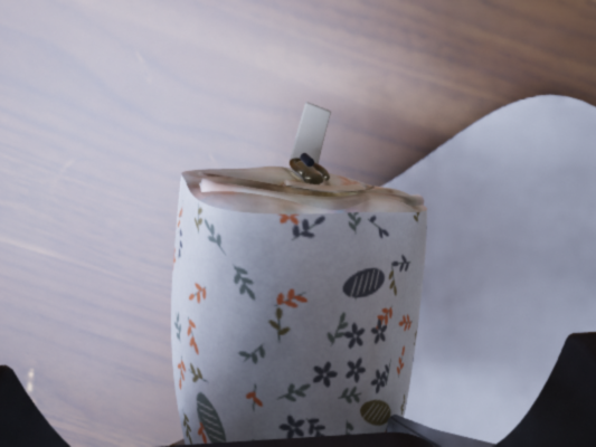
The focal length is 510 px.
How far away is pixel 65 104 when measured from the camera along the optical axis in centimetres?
21.0

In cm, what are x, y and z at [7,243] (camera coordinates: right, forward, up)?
(-12.7, 22.8, -0.9)

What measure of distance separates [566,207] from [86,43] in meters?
0.206

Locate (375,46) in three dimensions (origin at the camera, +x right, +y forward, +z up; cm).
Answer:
(3.0, 20.1, 7.0)

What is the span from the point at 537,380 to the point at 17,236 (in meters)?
0.245

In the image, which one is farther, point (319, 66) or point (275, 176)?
point (319, 66)

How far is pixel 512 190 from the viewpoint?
0.699 feet

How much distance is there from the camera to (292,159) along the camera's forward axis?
12.9cm

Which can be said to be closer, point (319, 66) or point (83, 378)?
point (319, 66)

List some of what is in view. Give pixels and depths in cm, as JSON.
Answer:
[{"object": "white patterned pen bag", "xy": [315, 272], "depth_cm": 11.3}]

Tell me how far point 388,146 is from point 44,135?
0.142 metres

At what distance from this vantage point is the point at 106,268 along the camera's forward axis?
0.757ft

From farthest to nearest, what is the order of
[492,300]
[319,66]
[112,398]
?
[112,398] → [492,300] → [319,66]

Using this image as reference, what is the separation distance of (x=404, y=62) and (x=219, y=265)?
0.136 metres

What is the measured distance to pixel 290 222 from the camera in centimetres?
10.7

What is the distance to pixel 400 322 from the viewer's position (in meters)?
0.138

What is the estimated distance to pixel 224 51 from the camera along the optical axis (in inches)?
7.99

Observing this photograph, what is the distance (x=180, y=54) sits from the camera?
20.4 cm
